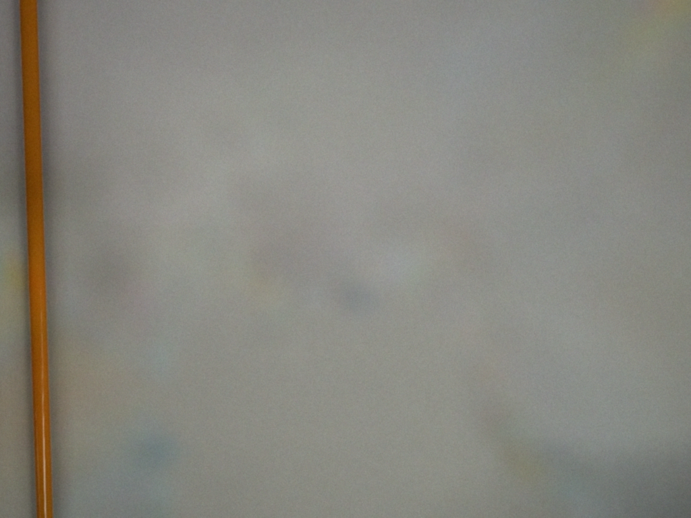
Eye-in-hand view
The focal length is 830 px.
Operator: What's the distance from my viewpoint to the surface at (47, 340)? Measure in centimetres. Round it. Answer in a sentence.
Robot: The surface at (47, 340) appears at a camera distance of 21 cm.
Operator: Camera-to-orange stick at (40, 329) range? Measure in centimetres. Round it. Answer in a sentence.
Robot: Along the camera's viewing axis, the orange stick at (40, 329) is 21 cm out.
Operator: what depth is the surface at (24, 25) at
Measure in centimetres. Round it. Answer in a sentence.
Robot: The distance from the camera to the surface at (24, 25) comes out to 20 cm.
